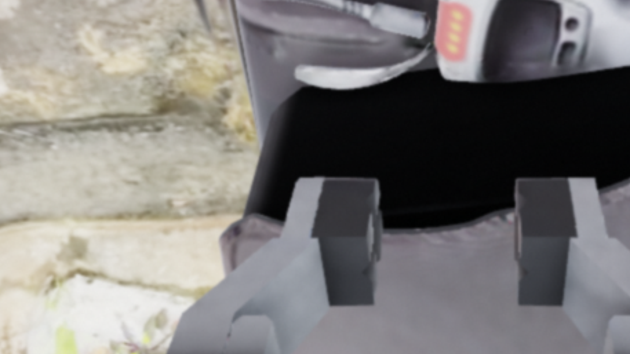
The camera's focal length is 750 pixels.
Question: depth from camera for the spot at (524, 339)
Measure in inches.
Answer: Depth: 9.4 inches.

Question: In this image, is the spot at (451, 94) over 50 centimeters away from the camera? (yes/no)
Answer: No.

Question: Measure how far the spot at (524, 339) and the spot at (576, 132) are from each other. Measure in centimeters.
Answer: About 8.0 centimeters apart.

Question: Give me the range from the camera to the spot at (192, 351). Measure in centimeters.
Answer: Its depth is about 11.4 centimeters.

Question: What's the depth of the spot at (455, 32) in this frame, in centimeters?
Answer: Maybe 28.9 centimeters.

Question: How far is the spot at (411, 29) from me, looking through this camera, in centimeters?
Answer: It's roughly 29.5 centimeters from the lens.

